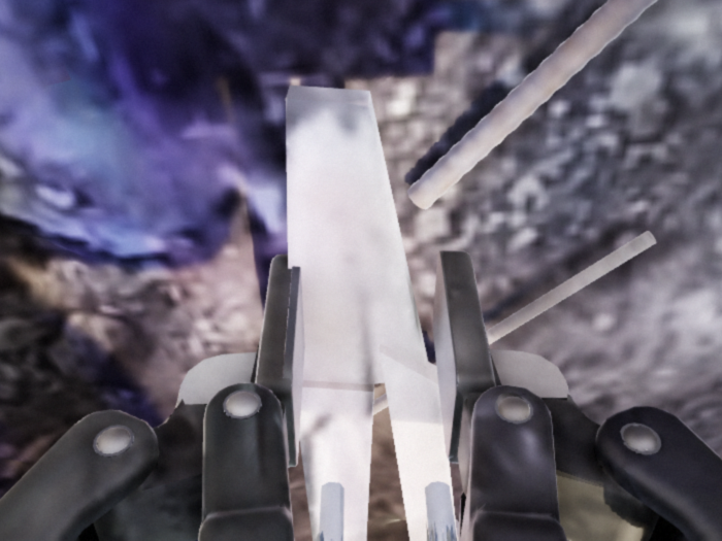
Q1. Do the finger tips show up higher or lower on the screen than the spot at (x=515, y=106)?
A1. Lower

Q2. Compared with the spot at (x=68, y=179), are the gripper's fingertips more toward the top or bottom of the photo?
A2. Bottom

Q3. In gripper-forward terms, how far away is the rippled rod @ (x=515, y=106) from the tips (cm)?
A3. Roughly 7.0 cm

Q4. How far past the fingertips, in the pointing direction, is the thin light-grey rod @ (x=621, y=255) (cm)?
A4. Roughly 7.0 cm

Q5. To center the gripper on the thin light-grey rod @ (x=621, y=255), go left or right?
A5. Right

